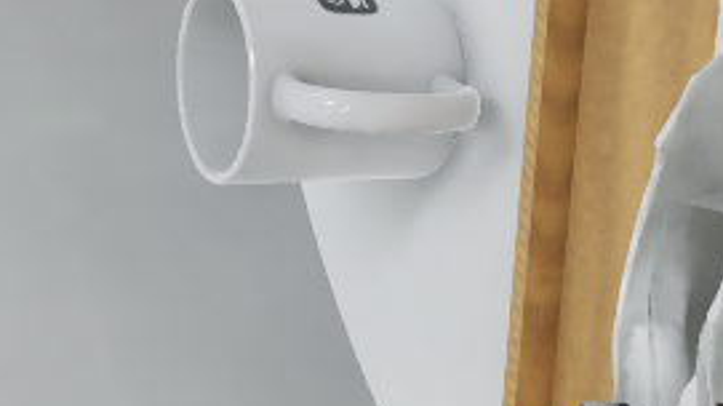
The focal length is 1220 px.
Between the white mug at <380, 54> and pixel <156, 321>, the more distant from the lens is pixel <156, 321>.
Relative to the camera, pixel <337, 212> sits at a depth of 24.2 inches.
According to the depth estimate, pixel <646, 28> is 15.5 inches from the camera.
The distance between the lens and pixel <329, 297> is 37.8 inches.
